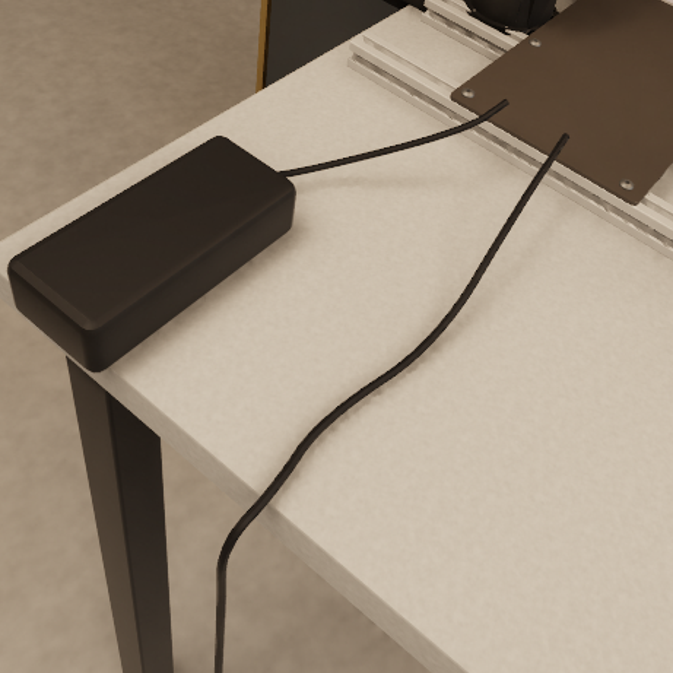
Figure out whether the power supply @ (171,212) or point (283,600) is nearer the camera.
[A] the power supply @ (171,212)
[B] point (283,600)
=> A
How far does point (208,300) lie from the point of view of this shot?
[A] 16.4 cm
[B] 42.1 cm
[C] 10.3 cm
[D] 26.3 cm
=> B
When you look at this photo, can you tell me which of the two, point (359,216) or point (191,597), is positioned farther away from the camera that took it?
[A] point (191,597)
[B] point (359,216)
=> A
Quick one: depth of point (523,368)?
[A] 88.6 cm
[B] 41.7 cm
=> B
